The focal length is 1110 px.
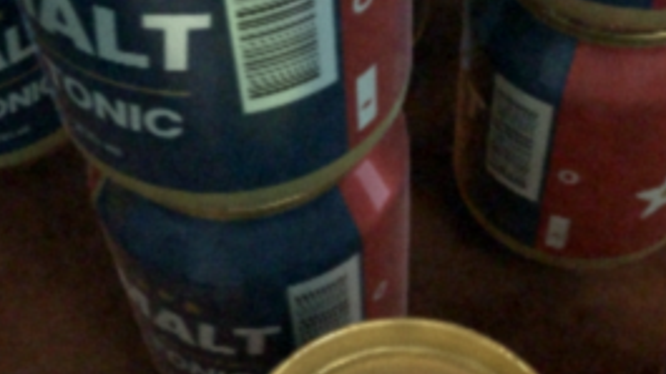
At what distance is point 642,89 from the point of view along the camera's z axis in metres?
0.22

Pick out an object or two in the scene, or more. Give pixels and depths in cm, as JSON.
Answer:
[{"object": "red blue can", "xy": [619, 159], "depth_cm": 23.9}]

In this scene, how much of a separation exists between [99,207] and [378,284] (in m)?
0.06

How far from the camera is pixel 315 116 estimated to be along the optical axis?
173mm

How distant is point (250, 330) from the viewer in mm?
220

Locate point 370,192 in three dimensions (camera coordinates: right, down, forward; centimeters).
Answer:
(0.7, 0.1, 21.0)

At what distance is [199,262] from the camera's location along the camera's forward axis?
20.5 cm

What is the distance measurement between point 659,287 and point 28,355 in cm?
16.2

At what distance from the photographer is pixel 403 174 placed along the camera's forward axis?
0.22 meters

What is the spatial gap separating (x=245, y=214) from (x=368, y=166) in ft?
0.09

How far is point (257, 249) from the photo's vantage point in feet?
0.67

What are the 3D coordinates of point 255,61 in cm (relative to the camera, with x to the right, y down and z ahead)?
(-1.1, -1.8, 15.8)

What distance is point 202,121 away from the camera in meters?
0.17

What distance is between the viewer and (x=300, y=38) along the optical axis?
0.16 metres
